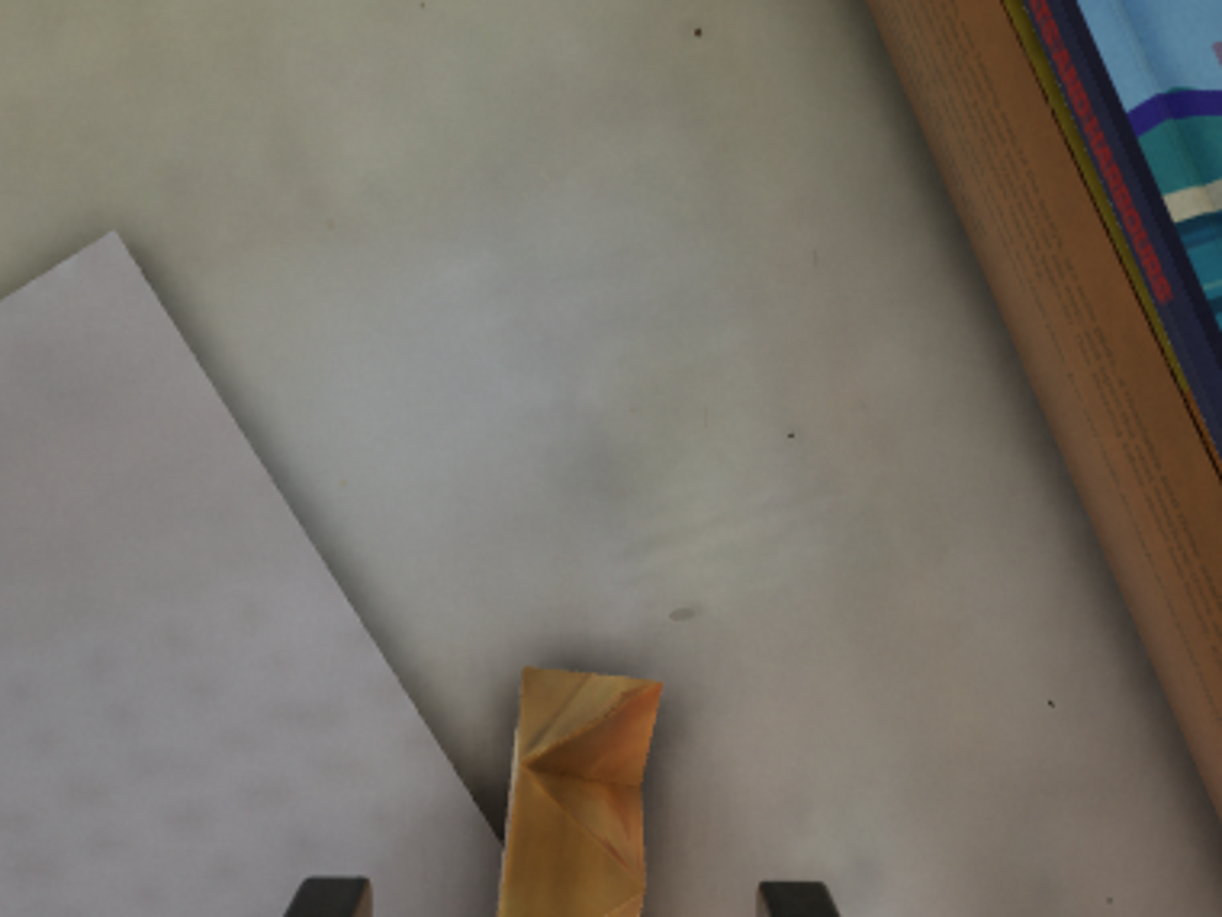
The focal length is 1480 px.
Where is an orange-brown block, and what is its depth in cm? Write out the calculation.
Pixel: (609, 731)
Edge pixels: (499, 881), (642, 896)
Span in pixels = √((642 − 499)² + (896 − 881)²) = 144 px
Real span ≈ 2.1 cm
Distance from the camera = focal length × real span ÷ span in pixels = 1480 × 2.1 ÷ 144 = 21.6 cm
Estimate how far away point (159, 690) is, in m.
0.245
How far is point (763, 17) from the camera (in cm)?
27.3
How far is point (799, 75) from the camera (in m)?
0.270
